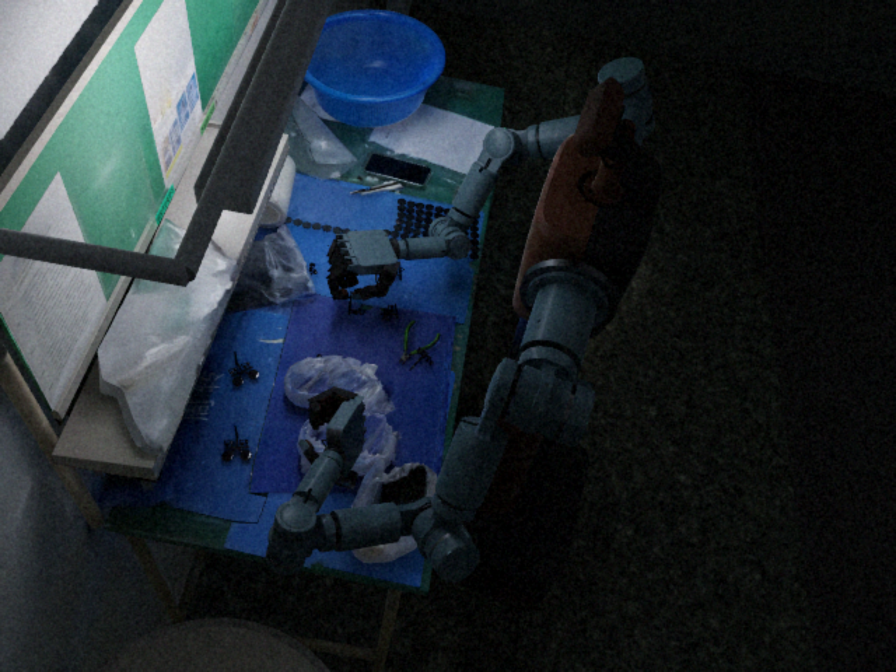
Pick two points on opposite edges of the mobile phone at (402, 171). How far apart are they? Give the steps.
Real size ≈ 16.6 cm
Edges: (367, 163), (428, 178)
Size in pixels = √((428 - 367)² + (178 - 163)²) = 63 px
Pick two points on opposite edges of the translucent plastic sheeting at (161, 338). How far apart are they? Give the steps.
Real size ≈ 15.4 cm
Edges: (113, 319), (204, 355)
Size in pixels = √((204 - 113)² + (355 - 319)²) = 98 px
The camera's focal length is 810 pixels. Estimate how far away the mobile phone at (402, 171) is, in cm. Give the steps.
Distance = focal length · real size / size in pixels = 810 · 16.6 / 63 = 213.4 cm
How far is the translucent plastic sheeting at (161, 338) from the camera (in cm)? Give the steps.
Distance = focal length · real size / size in pixels = 810 · 15.4 / 98 = 127.3 cm
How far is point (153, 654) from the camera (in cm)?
165.3
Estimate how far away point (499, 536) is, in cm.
227.8
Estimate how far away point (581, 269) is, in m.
1.304
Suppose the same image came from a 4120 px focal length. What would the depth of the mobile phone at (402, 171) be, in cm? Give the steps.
Distance = focal length · real size / size in pixels = 4120 · 16.6 / 63 = 1085.6 cm
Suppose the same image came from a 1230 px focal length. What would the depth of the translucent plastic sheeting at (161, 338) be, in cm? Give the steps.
Distance = focal length · real size / size in pixels = 1230 · 15.4 / 98 = 193.3 cm
